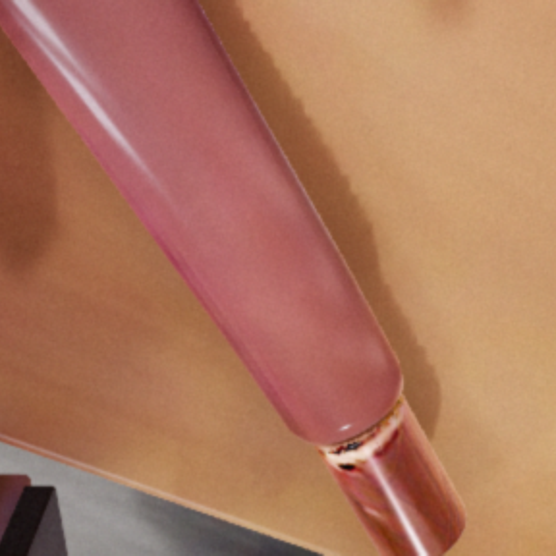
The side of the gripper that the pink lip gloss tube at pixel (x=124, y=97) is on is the left.
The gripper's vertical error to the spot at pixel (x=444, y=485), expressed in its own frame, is 2 cm down.
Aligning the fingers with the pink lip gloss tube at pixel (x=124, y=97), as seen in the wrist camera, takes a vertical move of 4 cm up.
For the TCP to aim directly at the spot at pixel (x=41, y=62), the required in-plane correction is 4 cm left and 4 cm up.
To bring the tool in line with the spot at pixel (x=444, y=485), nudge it right.
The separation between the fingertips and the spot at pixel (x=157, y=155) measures 5 cm.
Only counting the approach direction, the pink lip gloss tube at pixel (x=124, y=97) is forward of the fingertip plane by 4 cm.
